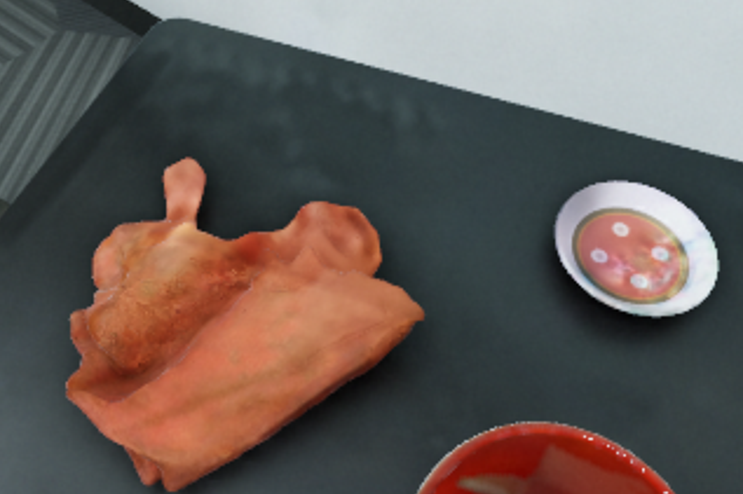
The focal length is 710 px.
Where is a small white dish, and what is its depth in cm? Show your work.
Position in the image: (631, 261)
Edges: (557, 249), (714, 249)
Span in pixels = 714 - 557 = 157 px
True span ~ 8.7 cm
Depth = focal length * true span / span in pixels = 710 * 8.7 / 157 = 39.3 cm
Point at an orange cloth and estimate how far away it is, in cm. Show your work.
Position in the image: (183, 401)
Edges: (93, 421), (342, 206)
Span in pixels = sqrt((342 - 93)**2 + (421 - 206)**2) = 329 px
True span ~ 15.4 cm
Depth = focal length * true span / span in pixels = 710 * 15.4 / 329 = 33.2 cm
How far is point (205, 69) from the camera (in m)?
0.464
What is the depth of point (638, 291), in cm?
38.2
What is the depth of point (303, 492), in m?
0.314
